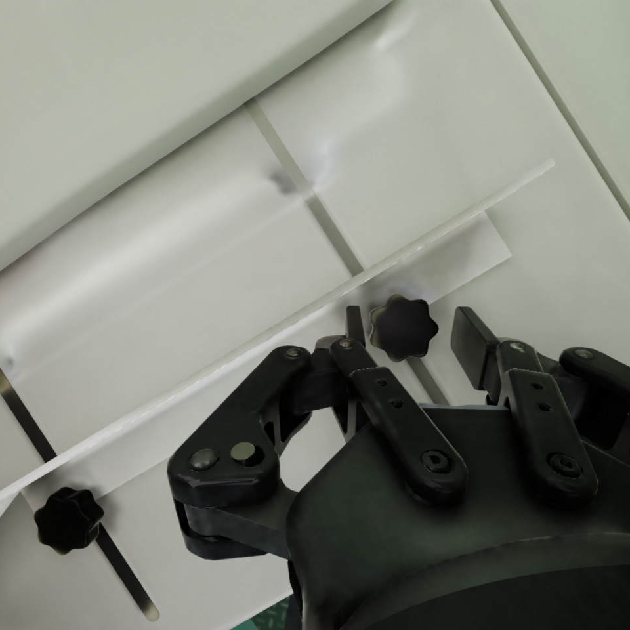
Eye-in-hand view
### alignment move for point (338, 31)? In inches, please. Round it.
Left: 1 inch and up: 5 inches.

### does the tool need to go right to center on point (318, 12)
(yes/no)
No.

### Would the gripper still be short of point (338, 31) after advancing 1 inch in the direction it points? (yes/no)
Yes.

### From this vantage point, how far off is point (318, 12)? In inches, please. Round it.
6 inches.

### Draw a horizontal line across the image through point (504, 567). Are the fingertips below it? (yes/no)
No.

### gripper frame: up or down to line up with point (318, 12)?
The gripper should go up.

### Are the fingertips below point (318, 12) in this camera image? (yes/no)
Yes.

